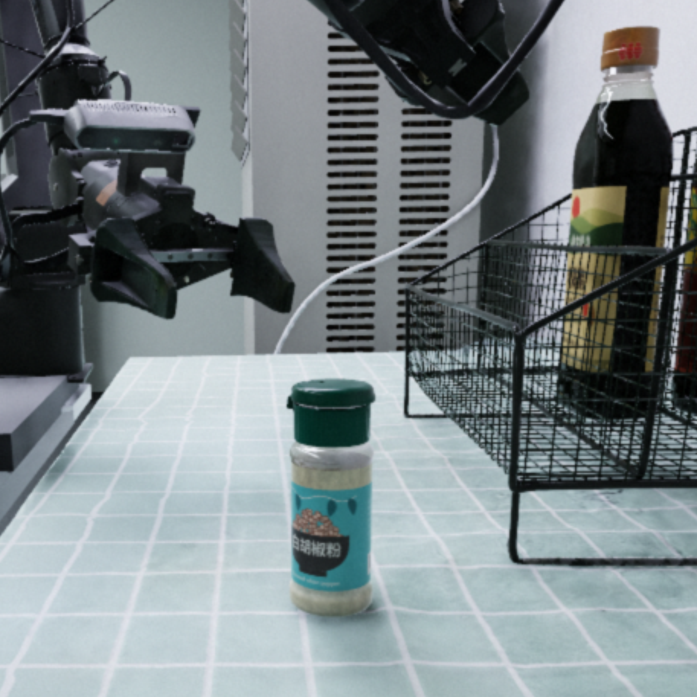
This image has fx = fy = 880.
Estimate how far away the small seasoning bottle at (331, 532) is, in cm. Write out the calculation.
True size ≈ 7.6 cm
Edges: (331, 448), (331, 617)
Size in the image = 617 - 448 = 169 px
Distance from the camera = focal length · true size / size in the image = 880 · 7.6 / 169 = 39.6 cm
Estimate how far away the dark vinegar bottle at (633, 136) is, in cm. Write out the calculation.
True size ≈ 5.5 cm
Edges: (581, 134), (672, 139)
Size in the image = √((672 - 581)² + (139 - 134)²) = 91 px
Distance from the camera = focal length · true size / size in the image = 880 · 5.5 / 91 = 53.2 cm
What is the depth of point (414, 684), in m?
0.33
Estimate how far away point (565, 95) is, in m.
1.21
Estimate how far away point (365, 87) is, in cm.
124.4
